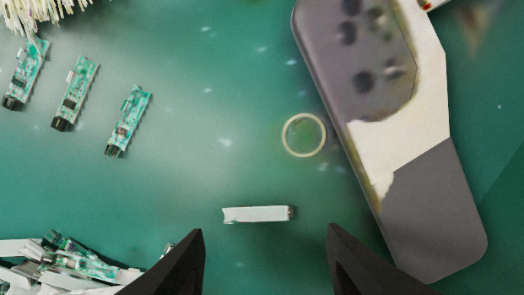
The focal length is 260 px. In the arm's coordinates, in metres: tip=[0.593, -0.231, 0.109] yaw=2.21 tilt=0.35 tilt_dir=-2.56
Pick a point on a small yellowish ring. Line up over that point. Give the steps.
Small yellowish ring: pixel (297, 155)
Going straight down, the gripper lands at: (263, 214)
Offset right in the image ~ 0.019 m
Offset up in the image ~ 0.031 m
Image right, in the arm's axes = (cos(yaw), sin(yaw)) = (cos(2.21), sin(2.21)) = (-0.597, 0.803)
Image up, in the arm's axes = (-sin(yaw), cos(yaw)) = (-0.803, -0.597)
Move = offset right * image right + offset up * image up = 0.019 * (-0.597, 0.803) + 0.031 * (-0.803, -0.597) = (-0.036, -0.003) m
Goal = tip + move = (0.593, -0.231) + (-0.036, -0.003) = (0.557, -0.234) m
Length of the move = sqrt((-0.036)**2 + (-0.003)**2) = 0.036 m
Lined up before the move (within 0.02 m)? 0.036 >= 0.02, so no
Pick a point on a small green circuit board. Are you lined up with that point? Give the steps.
Small green circuit board: pixel (63, 118)
Going straight down, the gripper lands at: (263, 214)
Offset right in the image ~ -0.094 m
Offset up in the image ~ 0.053 m
Image right, in the arm's axes = (cos(yaw), sin(yaw)) = (cos(2.21), sin(2.21)) = (-0.597, 0.803)
Image up, in the arm's axes = (-sin(yaw), cos(yaw)) = (-0.803, -0.597)
Move = offset right * image right + offset up * image up = -0.094 * (-0.597, 0.803) + 0.053 * (-0.803, -0.597) = (0.014, -0.107) m
Goal = tip + move = (0.593, -0.231) + (0.014, -0.107) = (0.607, -0.338) m
Length of the move = sqrt(0.014**2 + (-0.107)**2) = 0.108 m
Lined up (within 0.02 m)? 0.108 >= 0.02, so no
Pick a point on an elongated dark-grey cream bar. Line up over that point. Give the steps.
Elongated dark-grey cream bar: pixel (345, 40)
Going straight down, the gripper lands at: (263, 214)
Offset right in the image ~ 0.039 m
Offset up in the image ~ 0.082 m
Image right, in the arm's axes = (cos(yaw), sin(yaw)) = (cos(2.21), sin(2.21)) = (-0.597, 0.803)
Image up, in the arm's axes = (-sin(yaw), cos(yaw)) = (-0.803, -0.597)
Move = offset right * image right + offset up * image up = 0.039 * (-0.597, 0.803) + 0.082 * (-0.803, -0.597) = (-0.089, -0.018) m
Goal = tip + move = (0.593, -0.231) + (-0.089, -0.018) = (0.504, -0.249) m
Length of the move = sqrt((-0.089)**2 + (-0.018)**2) = 0.091 m
Lined up before the move (within 0.02 m)? 0.091 >= 0.02, so no
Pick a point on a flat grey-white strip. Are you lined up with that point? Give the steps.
Flat grey-white strip: pixel (44, 270)
Going straight down, the gripper lands at: (263, 214)
Offset right in the image ~ -0.108 m
Offset up in the image ~ -0.019 m
Image right, in the arm's axes = (cos(yaw), sin(yaw)) = (cos(2.21), sin(2.21)) = (-0.597, 0.803)
Image up, in the arm's axes = (-sin(yaw), cos(yaw)) = (-0.803, -0.597)
Move = offset right * image right + offset up * image up = -0.108 * (-0.597, 0.803) + (-0.019) * (-0.803, -0.597) = (0.080, -0.075) m
Goal = tip + move = (0.593, -0.231) + (0.080, -0.075) = (0.673, -0.306) m
Length of the move = sqrt(0.080**2 + (-0.075)**2) = 0.110 m
Lined up (within 0.02 m)? 0.110 >= 0.02, so no
